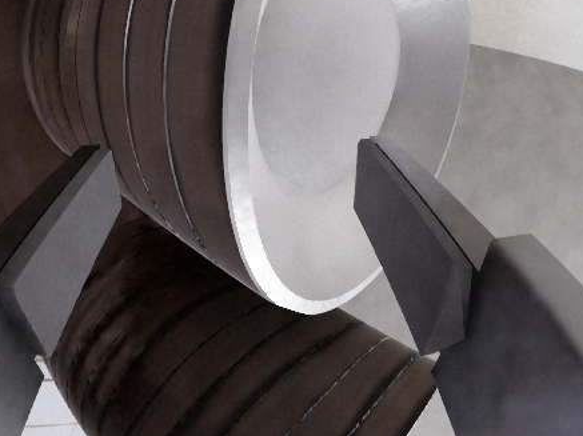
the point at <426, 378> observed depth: 7.9 in
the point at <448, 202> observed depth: 2.1 in
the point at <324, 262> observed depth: 7.5 in
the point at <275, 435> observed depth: 6.6 in
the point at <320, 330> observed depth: 9.0 in
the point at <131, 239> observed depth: 11.1 in
